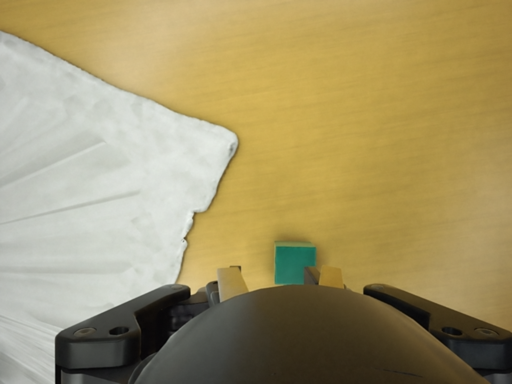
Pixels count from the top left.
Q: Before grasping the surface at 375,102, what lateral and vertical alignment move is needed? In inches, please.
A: Right: 3.4 in, up: 4.9 in.
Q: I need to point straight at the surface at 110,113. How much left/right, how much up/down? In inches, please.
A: Left: 4.9 in, up: 4.6 in.
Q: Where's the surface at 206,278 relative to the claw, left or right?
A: Left.
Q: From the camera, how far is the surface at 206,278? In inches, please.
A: 10.2 in.
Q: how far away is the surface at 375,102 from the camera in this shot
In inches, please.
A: 10.1 in.
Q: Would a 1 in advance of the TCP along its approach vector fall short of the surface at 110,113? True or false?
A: True.
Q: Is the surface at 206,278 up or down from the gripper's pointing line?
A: Down.
